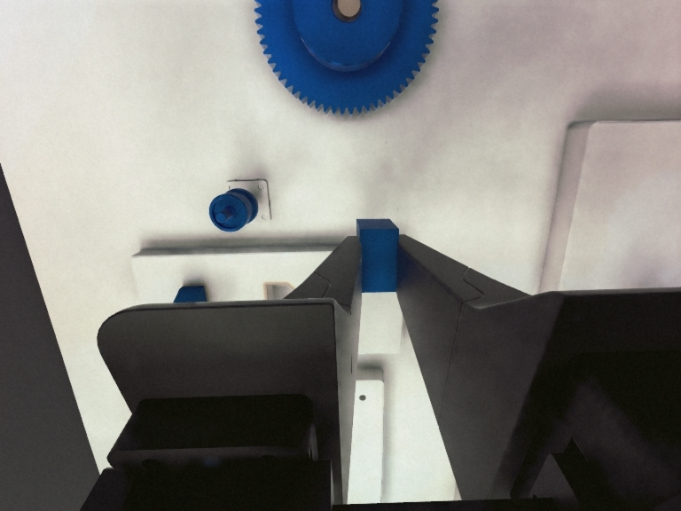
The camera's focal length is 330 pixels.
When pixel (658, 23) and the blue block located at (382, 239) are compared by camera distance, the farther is pixel (658, 23).
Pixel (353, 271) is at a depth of 7.7cm.
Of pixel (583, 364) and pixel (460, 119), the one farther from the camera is pixel (460, 119).
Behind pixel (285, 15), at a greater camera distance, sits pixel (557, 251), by 2.8cm.
